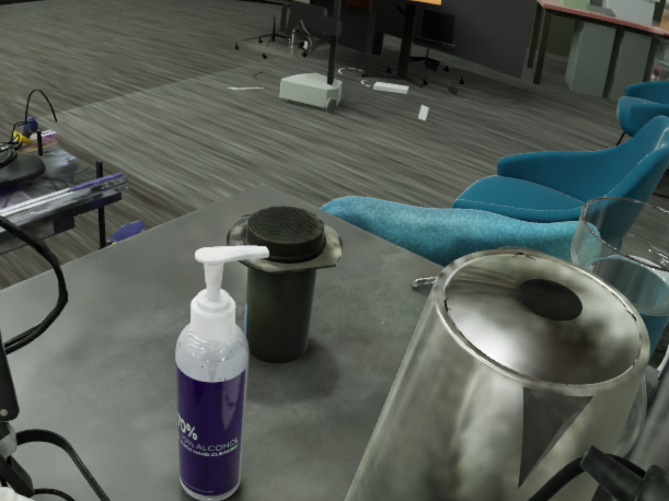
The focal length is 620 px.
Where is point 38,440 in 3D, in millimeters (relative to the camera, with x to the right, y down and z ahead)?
(-170, 116, 327)

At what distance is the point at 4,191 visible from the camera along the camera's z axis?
0.948 meters

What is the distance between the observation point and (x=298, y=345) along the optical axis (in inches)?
23.08

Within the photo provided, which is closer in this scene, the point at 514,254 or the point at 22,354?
the point at 514,254

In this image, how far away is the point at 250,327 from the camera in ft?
1.898

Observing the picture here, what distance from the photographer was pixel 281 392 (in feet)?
1.824

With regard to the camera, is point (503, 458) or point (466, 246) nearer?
point (503, 458)

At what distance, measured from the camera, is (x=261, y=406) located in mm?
537

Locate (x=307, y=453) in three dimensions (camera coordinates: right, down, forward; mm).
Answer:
(-19, 168, 498)

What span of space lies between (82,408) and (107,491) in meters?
0.095

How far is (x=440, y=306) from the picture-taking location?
289 mm

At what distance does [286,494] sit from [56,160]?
86.1 cm

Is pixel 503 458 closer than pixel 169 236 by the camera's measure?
Yes

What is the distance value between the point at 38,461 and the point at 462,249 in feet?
2.567

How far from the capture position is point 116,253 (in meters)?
0.712

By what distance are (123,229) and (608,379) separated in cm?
105.9

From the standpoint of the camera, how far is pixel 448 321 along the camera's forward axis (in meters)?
0.280
